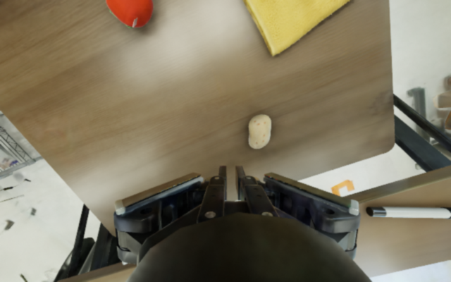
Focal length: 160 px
* **the potato at (256, 130) grasp width (metres):** 0.03
* **the potato at (256, 130) length (metres):** 0.06
* **Euclidean distance the potato at (256, 130) to the marker at (387, 211) (metres):** 0.17
